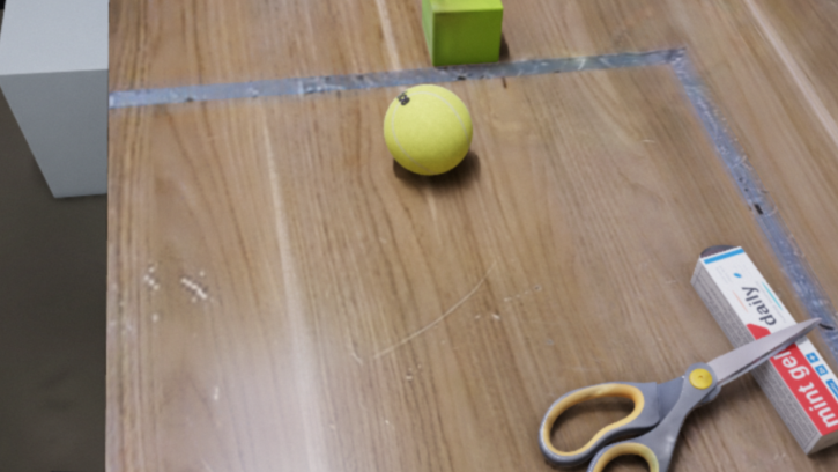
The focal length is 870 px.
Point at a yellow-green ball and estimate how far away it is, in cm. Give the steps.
Pixel: (425, 141)
Endpoints: (428, 84), (428, 174)
Size in pixels = 174 - 84 = 90 px
Actual size: about 6.3 cm
Distance from the camera = focal length * actual size / size in pixels = 870 * 6.3 / 90 = 60.9 cm
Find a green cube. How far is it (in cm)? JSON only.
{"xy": [460, 14], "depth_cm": 68.9}
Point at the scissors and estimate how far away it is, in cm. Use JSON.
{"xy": [655, 415], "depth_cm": 52.7}
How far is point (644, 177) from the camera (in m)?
0.676
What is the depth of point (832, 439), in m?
0.541
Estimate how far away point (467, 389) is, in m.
0.547
